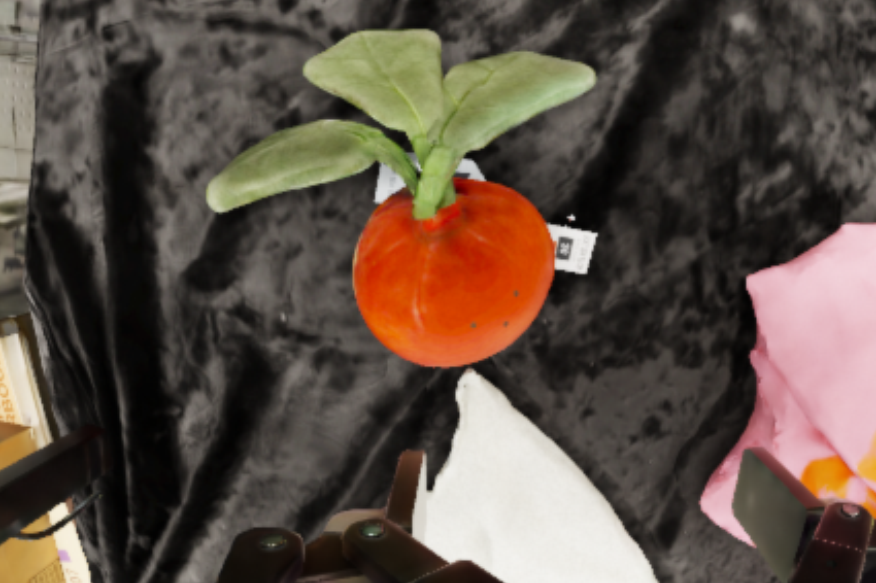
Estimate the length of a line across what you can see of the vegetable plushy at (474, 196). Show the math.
Real size ≈ 15.1 cm
Edges: (305, 62), (569, 271)
Size in pixels = √((569 − 305)² + (271 − 62)²) = 337 px
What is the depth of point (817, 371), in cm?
23.9
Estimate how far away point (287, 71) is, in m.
0.264
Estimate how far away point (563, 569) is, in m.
0.271
